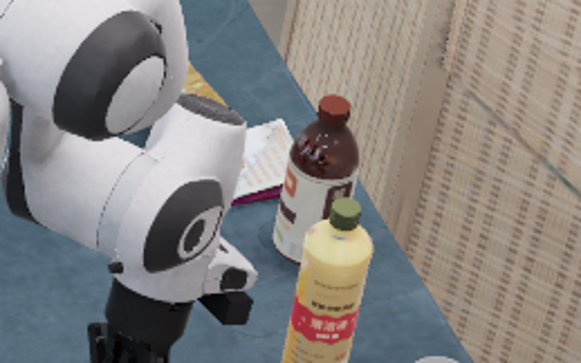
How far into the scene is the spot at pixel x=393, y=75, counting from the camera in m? 4.25 m
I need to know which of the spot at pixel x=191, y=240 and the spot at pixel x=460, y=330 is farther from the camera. the spot at pixel x=460, y=330
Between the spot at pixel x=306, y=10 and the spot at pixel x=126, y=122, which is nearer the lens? the spot at pixel x=126, y=122
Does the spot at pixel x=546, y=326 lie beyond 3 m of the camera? yes
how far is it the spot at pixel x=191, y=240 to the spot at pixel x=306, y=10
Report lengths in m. 1.65 m
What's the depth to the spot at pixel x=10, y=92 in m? 2.60 m
